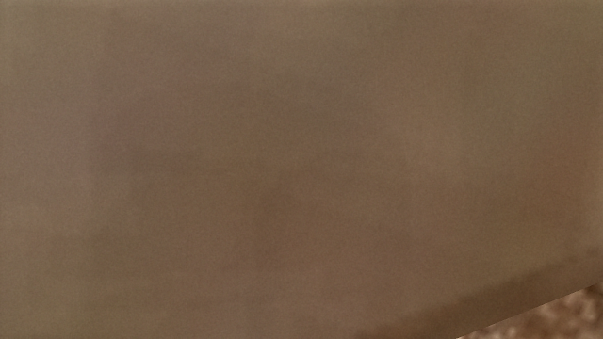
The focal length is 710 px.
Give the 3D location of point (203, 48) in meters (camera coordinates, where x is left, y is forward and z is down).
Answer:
(0.005, 0.040, -0.007)

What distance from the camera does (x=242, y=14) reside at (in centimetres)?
4.1

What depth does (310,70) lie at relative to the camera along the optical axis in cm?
4.3

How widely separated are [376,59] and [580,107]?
1.9 cm

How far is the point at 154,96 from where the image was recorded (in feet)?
0.129

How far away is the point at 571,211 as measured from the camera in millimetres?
56

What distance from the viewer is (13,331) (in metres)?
0.038

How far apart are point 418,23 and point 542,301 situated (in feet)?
0.086

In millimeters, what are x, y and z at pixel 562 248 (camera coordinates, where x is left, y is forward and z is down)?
(-20, 56, 6)

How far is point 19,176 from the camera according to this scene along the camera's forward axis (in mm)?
37

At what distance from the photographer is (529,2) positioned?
50mm

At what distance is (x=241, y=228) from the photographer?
0.043 meters

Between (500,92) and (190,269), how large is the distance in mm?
25

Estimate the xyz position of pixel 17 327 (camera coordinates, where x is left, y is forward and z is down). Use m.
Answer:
(0.015, 0.038, 0.008)

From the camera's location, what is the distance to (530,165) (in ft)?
0.173
